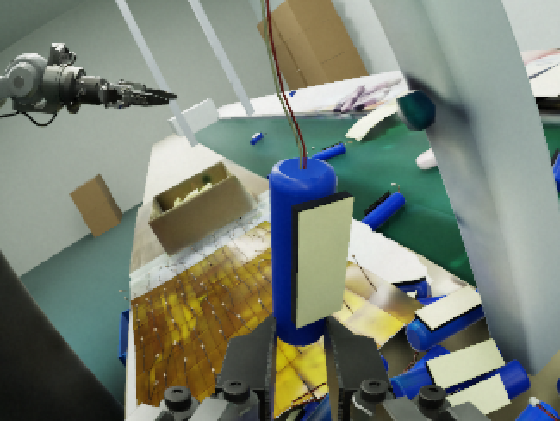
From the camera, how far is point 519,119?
144 millimetres

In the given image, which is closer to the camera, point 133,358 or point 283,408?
point 283,408

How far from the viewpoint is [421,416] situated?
2.74 inches

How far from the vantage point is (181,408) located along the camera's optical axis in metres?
0.08

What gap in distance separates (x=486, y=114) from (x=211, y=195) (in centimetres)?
52.6

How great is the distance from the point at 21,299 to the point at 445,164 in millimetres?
384

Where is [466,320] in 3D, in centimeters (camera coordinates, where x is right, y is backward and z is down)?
(11.3, -23.0, 6.9)

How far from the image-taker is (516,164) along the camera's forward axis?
0.15 metres

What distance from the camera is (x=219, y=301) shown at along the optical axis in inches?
17.43

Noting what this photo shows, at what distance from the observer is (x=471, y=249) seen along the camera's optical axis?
0.599ft

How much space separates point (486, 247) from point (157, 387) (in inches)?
12.26

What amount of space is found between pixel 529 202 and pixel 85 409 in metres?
0.42

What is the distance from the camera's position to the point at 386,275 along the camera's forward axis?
35.1 centimetres

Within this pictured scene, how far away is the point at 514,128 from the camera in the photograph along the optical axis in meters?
0.14

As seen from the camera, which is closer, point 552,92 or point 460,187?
point 460,187

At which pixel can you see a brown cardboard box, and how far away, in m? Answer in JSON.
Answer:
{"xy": [190, 219], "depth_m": 0.630}

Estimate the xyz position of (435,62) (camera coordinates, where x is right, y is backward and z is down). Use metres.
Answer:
(0.057, -0.136, -0.053)

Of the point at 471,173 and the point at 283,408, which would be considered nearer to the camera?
the point at 471,173
